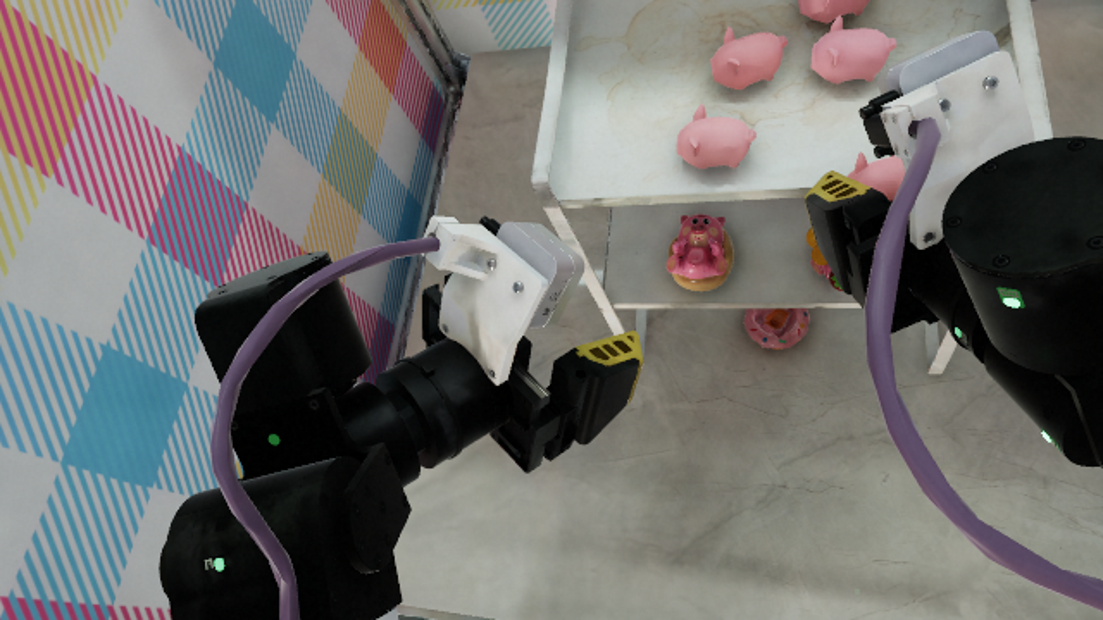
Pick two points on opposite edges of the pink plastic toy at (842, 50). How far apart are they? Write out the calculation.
Physical size ~ 4.1 cm
Opposite edges: (820, 39), (880, 69)
Size in pixels = sqrt((880 - 820)**2 + (69 - 39)**2) = 67 px
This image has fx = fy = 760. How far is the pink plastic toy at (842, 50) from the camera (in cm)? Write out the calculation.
Distance from the camera = focal length * physical size / size in pixels = 760 * 4.1 / 67 = 46.5 cm
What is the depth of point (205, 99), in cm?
65.3
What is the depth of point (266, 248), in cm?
73.0
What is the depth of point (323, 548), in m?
0.28
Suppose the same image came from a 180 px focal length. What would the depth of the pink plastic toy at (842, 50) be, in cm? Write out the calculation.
Distance from the camera = focal length * physical size / size in pixels = 180 * 4.1 / 67 = 11.0 cm
